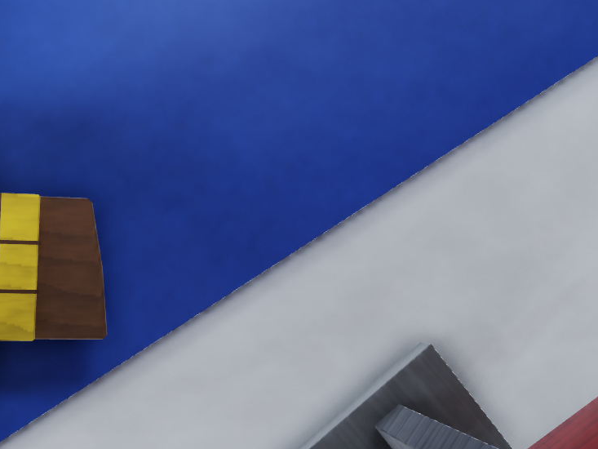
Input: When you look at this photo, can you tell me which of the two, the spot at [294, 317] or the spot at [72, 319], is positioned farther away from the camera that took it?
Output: The spot at [294, 317].
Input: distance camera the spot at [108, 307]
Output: 0.220 metres.
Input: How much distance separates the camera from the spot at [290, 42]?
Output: 0.232 metres.
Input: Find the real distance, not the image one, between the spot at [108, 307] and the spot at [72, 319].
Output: 0.023 metres.
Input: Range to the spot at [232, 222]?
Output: 0.227 metres.
